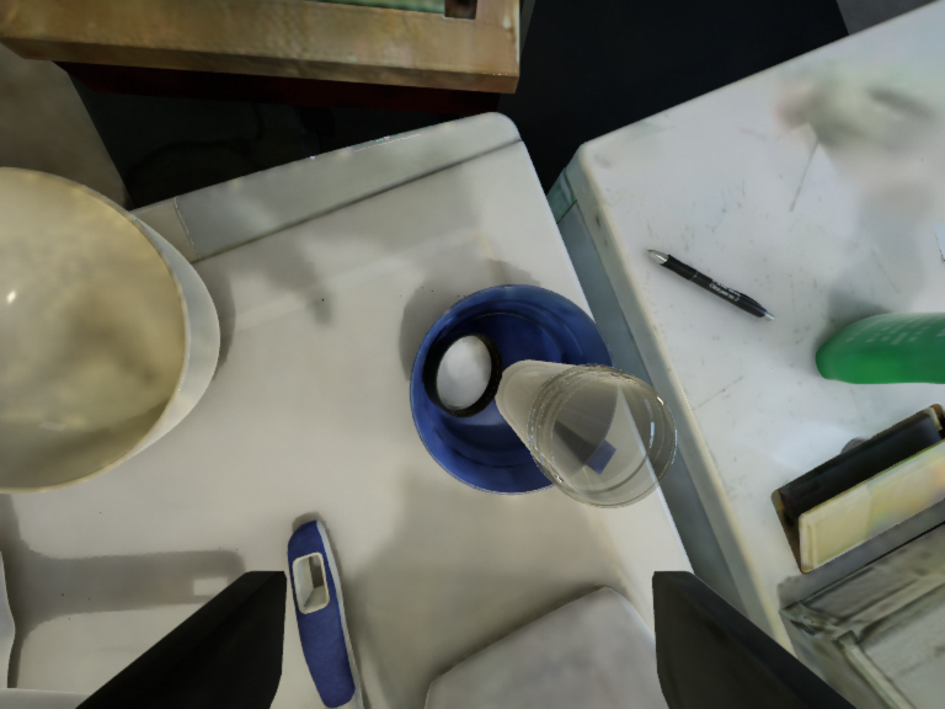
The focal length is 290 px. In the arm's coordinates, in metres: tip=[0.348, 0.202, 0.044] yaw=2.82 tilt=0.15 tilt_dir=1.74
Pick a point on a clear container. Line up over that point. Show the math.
Clear container: at (604, 419)
Where the gripper would land: (457, 427)
Gap right in the image ≈ 0.067 m
Gap up in the image ≈ 0.019 m
Image right, in the arm's axes = (cos(yaw), sin(yaw)) = (cos(2.82), sin(2.82)) = (-0.949, 0.316)
Image up, in the arm's axes = (-sin(yaw), cos(yaw)) = (-0.316, -0.949)
Move = gap right × image right + gap up × image up = 0.067 × (-0.949, 0.316) + 0.019 × (-0.316, -0.949) = (-0.070, 0.003) m
Goal = tip + move = (0.348, 0.202) + (-0.070, 0.003) = (0.278, 0.205) m
Distance to move = √((-0.070)² + 0.003²) = 0.070 m
Lined up already (within 0.02 m)? 0.070 ≥ 0.02, so no
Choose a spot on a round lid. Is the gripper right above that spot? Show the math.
Round lid: at (465, 367)
Where the gripper would land: (457, 427)
Gap right in the image ≈ 0.005 m
Gap up in the image ≈ 0.041 m
Image right, in the arm's axes = (cos(yaw), sin(yaw)) = (cos(2.82), sin(2.82)) = (-0.949, 0.316)
Image up, in the arm's axes = (-sin(yaw), cos(yaw)) = (-0.316, -0.949)
Move = gap right × image right + gap up × image up = 0.005 × (-0.949, 0.316) + 0.041 × (-0.316, -0.949) = (-0.018, -0.037) m
Goal = tip + move = (0.348, 0.202) + (-0.018, -0.037) = (0.330, 0.165) m
Distance to move = √((-0.018)² + (-0.037)²) = 0.041 m
Lined up (within 0.02 m)? 0.041 ≥ 0.02, so no
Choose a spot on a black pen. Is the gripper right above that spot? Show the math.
Black pen: at (674, 265)
Where the gripper would land: (457, 427)
Gap right in the image ≈ 0.210 m
Gap up in the image ≈ 0.132 m
Image right, in the arm's axes = (cos(yaw), sin(yaw)) = (cos(2.82), sin(2.82)) = (-0.949, 0.316)
Image up, in the arm's axes = (-sin(yaw), cos(yaw)) = (-0.316, -0.949)
Move = gap right × image right + gap up × image up = 0.210 × (-0.949, 0.316) + 0.132 × (-0.316, -0.949) = (-0.241, -0.059) m
Goal = tip + move = (0.348, 0.202) + (-0.241, -0.059) = (0.107, 0.143) m
Distance to move = √((-0.241)² + (-0.059)²) = 0.248 m
Lined up (within 0.02 m)? 0.248 ≥ 0.02, so no
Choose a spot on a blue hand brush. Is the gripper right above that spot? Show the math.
Blue hand brush: at (316, 632)
Where the gripper would land: (457, 427)
Gap right in the image ≈ -0.081 m
Gap up in the image ≈ -0.110 m
Image right, in the arm's axes = (cos(yaw), sin(yaw)) = (cos(2.82), sin(2.82)) = (-0.949, 0.316)
Image up, in the arm's axes = (-sin(yaw), cos(yaw)) = (-0.316, -0.949)
Move = gap right × image right + gap up × image up = -0.081 × (-0.949, 0.316) + (-0.110) × (-0.316, -0.949) = (0.112, 0.079) m
Goal = tip + move = (0.348, 0.202) + (0.112, 0.079) = (0.460, 0.281) m
Distance to move = √(0.112² + 0.079²) = 0.137 m
Lined up (within 0.02 m)? 0.137 ≥ 0.02, so no
